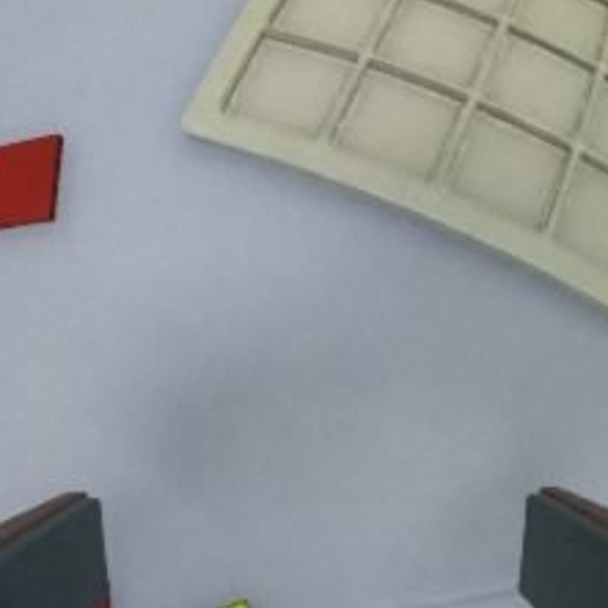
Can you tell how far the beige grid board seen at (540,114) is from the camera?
Approximately 13.1 centimetres

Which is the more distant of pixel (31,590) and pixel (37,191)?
Pixel (37,191)

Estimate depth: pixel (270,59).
Approximately 13.7 centimetres

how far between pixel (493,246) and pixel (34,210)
Approximately 11.9 centimetres

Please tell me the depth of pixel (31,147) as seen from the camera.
Approximately 14.0 centimetres

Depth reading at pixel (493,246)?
Approximately 12.4 centimetres

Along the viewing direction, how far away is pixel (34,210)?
Approximately 13.7 centimetres

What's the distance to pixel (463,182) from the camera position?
Approximately 12.9 centimetres

